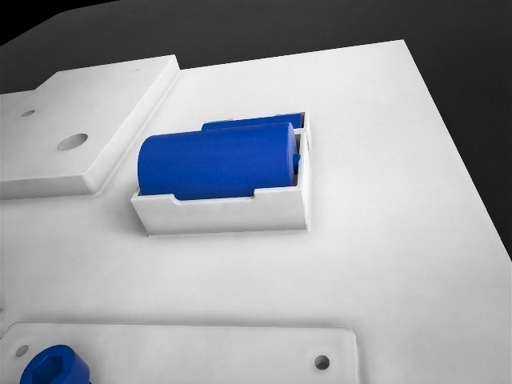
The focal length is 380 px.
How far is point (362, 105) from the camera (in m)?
0.205
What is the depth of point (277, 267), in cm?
13.1
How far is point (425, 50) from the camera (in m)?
0.258
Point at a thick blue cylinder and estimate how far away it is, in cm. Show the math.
Position in the image: (253, 152)
Edges: (137, 172), (300, 156)
Size in pixels = √((300 − 137)² + (172 − 156)²) = 164 px
Physical size ≈ 6.2 cm
Depth = focal length × physical size / size in pixels = 380 × 6.2 / 164 = 14.4 cm
